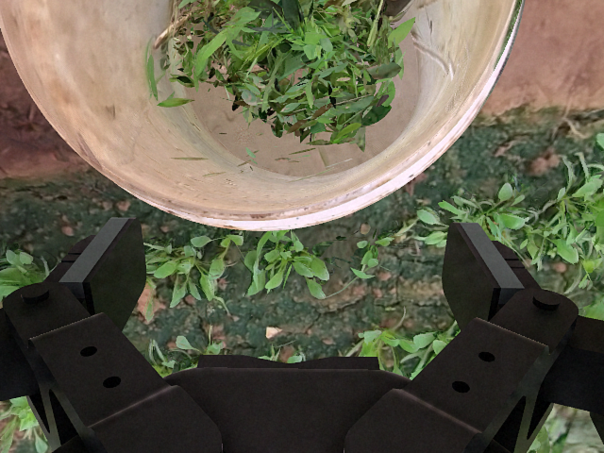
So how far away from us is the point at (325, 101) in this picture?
Close to 0.46 m.
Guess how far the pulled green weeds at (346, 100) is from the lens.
0.45 m or so.
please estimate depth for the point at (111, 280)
It's about 0.13 m away.
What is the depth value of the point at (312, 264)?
0.60 m.
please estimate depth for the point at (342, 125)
About 0.46 m from the camera.
